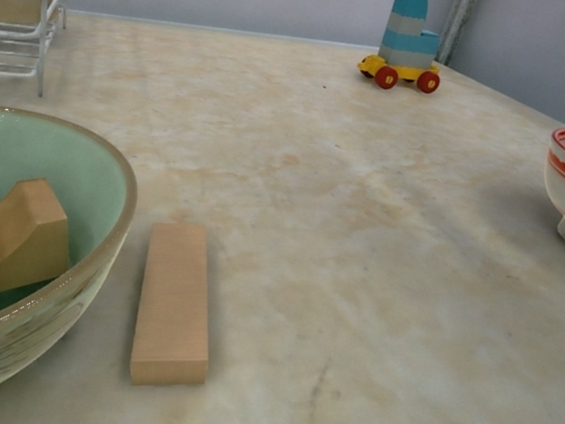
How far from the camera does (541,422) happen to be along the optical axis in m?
0.158

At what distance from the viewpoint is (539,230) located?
28.7cm

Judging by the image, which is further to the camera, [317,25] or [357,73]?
[317,25]

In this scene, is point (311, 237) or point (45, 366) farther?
point (311, 237)

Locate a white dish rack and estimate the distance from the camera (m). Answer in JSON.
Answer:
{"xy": [43, 48], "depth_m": 0.295}

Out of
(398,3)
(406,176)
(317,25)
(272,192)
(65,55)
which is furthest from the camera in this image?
(317,25)

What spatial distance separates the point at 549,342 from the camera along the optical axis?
0.196m

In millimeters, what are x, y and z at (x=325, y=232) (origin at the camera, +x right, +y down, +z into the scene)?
(25, 12, 236)

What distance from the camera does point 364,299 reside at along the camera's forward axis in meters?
0.195

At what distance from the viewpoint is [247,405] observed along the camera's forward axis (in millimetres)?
140

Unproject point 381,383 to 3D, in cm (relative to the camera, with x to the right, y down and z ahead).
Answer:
(3.9, 6.7, 15.8)

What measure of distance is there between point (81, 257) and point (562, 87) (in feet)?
2.324

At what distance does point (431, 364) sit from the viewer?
0.561 feet

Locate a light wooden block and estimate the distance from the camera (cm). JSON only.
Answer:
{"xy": [176, 258], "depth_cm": 17.2}

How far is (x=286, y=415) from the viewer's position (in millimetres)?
140

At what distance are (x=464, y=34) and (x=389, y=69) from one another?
1.253 feet

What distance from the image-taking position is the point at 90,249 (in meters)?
0.139

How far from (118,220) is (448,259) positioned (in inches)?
7.56

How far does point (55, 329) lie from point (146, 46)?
0.471 m
